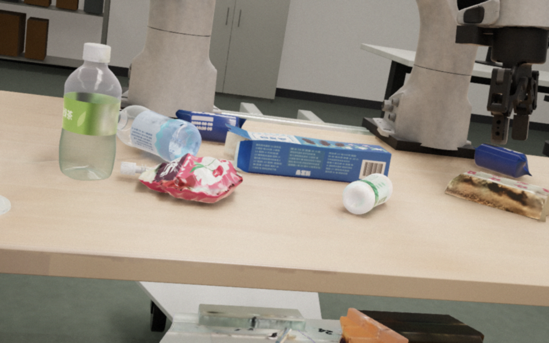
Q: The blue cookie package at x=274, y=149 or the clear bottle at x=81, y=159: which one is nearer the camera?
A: the clear bottle
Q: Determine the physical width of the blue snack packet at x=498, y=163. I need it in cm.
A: about 4.6cm
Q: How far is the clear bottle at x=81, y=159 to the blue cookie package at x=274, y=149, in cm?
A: about 27.8cm
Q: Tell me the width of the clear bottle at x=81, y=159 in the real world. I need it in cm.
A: about 6.2cm
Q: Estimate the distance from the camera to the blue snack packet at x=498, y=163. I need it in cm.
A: about 122.5cm
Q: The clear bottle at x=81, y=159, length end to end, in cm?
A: about 13.7cm
